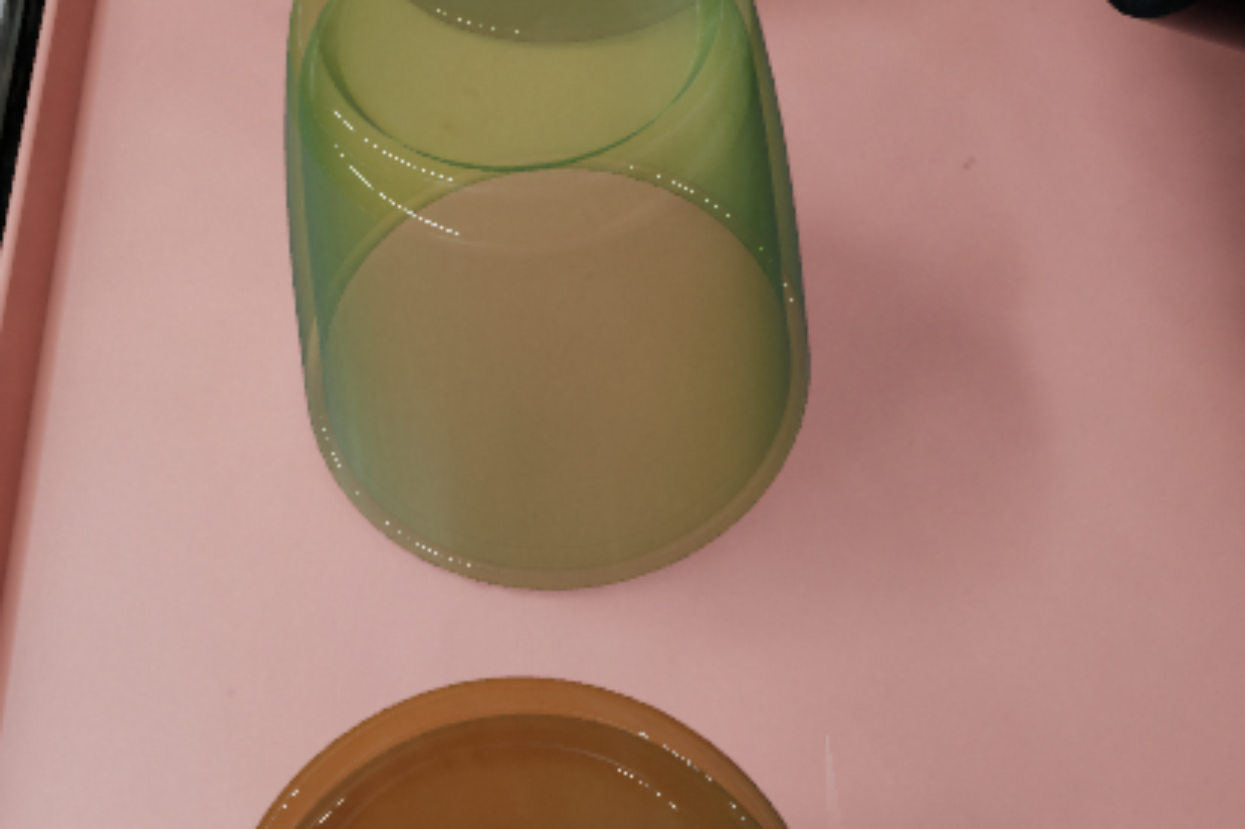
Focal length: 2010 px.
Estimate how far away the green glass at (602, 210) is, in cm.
28.3
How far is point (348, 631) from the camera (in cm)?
31.7
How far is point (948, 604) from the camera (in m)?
0.308
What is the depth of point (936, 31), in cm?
37.3
